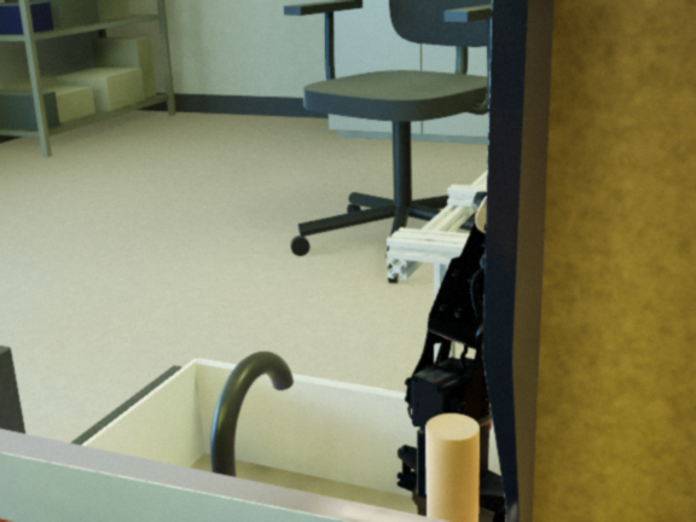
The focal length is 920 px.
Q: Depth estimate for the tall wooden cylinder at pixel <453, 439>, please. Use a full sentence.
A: From where the picture was taken, the tall wooden cylinder at pixel <453, 439> is about 49.0 cm away.
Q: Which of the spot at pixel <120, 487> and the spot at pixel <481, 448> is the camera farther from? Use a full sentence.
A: Checking the spot at pixel <120, 487> against the spot at pixel <481, 448>, the farther from the camera turns out to be the spot at pixel <481, 448>.
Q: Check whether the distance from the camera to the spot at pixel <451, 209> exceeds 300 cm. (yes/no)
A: no
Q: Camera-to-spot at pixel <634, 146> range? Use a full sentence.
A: In camera coordinates, the spot at pixel <634, 146> has a depth of 35.3 cm.
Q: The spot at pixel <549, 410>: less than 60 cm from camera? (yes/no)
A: yes
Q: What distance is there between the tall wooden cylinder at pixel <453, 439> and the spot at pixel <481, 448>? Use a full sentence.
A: The spot at pixel <481, 448> lies at a distance from the tall wooden cylinder at pixel <453, 439> of about 11.3 cm.
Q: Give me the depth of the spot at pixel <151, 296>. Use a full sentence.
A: The camera sees the spot at pixel <151, 296> at a depth of 243.6 cm.
